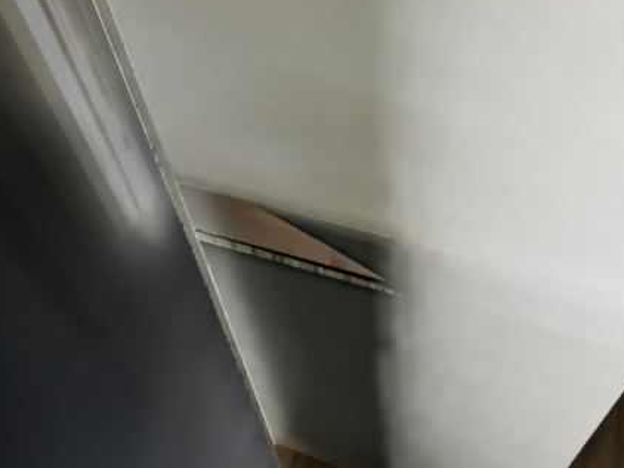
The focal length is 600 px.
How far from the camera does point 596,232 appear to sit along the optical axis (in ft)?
1.957

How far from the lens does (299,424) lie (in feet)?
4.645

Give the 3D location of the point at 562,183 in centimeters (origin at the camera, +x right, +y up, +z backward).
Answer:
(23.8, 4.8, -56.6)

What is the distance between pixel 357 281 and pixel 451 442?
49.0 cm

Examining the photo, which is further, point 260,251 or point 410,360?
point 410,360

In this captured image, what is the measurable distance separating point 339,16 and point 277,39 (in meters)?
0.074

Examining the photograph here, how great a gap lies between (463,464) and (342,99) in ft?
2.934

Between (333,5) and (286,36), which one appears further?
(286,36)

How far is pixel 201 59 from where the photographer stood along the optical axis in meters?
0.630

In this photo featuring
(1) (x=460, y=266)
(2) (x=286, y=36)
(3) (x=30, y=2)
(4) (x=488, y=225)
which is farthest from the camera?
(1) (x=460, y=266)

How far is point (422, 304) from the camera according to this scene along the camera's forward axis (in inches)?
32.39

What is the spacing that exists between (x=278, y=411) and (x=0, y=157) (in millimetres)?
1101

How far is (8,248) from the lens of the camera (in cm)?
43.6

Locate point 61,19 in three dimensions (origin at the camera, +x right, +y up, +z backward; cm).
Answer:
(-17.7, 15.1, -42.7)

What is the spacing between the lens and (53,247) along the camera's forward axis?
479 millimetres

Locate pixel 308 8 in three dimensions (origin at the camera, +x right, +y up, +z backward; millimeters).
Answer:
(-3, 200, -529)

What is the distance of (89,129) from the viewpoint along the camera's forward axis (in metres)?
0.483

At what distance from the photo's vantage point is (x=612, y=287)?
0.647m

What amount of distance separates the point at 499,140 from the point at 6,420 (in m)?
0.479

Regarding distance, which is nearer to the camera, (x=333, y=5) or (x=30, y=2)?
(x=30, y=2)

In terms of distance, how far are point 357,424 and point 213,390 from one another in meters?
0.510

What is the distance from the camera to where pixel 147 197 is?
581mm

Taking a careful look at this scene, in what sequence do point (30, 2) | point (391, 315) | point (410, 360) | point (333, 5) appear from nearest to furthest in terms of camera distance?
point (30, 2) → point (333, 5) → point (391, 315) → point (410, 360)
